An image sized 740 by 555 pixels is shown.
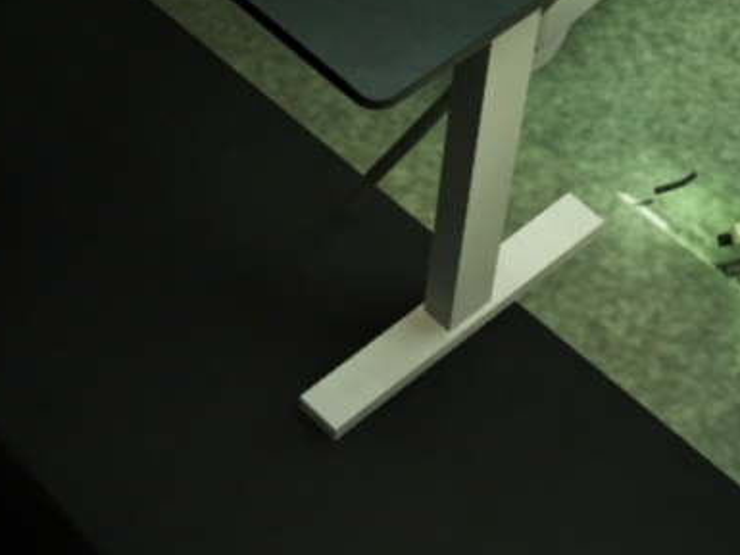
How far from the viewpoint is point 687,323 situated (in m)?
2.592

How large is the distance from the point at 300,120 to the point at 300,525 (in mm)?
668

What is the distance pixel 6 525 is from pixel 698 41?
1.282 meters

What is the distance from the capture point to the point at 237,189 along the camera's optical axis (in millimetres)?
2686

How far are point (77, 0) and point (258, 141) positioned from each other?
1.282 feet

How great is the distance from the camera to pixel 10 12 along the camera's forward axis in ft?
9.399

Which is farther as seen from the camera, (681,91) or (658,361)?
(681,91)

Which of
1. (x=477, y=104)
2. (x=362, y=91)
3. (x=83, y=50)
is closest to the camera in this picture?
(x=362, y=91)

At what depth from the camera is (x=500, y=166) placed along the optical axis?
2.298 metres

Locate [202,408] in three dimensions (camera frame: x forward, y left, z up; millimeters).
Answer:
(2471, 218, -170)

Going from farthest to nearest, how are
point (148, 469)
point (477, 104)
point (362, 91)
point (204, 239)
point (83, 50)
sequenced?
point (83, 50) > point (204, 239) > point (148, 469) > point (477, 104) > point (362, 91)

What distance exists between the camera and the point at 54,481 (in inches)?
94.35

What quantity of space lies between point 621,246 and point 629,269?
0.040 metres

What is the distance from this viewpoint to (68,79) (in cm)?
279.1

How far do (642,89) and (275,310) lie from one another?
67.9cm

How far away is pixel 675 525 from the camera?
240.5cm

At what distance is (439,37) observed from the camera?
6.122 feet

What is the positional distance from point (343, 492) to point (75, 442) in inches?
13.74

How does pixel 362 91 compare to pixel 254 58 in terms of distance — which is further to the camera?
pixel 254 58

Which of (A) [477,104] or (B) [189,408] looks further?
(B) [189,408]

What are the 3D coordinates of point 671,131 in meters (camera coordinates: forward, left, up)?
(2.792, -0.440, 0.213)

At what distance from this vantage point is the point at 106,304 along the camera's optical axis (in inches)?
100.76

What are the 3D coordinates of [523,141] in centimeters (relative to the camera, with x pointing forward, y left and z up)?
(276.8, -22.3, 19.8)
